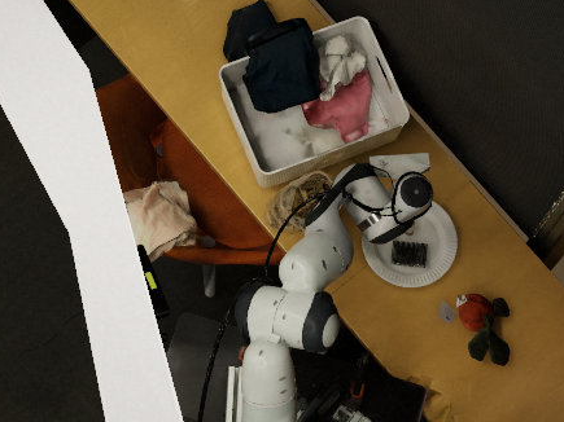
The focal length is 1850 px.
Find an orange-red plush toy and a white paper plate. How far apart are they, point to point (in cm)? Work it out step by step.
Orange-red plush toy: at (471, 307), depth: about 425.8 cm
White paper plate: at (440, 229), depth: about 437.9 cm
Gap in the image plane: about 18.4 cm
Depth gap = 437.9 - 425.8 = 12.1 cm
Straight-line distance = sqrt(gap in the image plane^2 + depth gap^2) = sqrt(18.4^2 + 12.1^2) = 22.0 cm
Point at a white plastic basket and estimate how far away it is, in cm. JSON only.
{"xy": [309, 149], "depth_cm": 443.1}
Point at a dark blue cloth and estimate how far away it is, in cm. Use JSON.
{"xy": [278, 80], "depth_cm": 436.6}
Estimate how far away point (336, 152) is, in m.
4.31
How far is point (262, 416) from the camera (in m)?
3.67
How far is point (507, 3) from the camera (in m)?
3.67
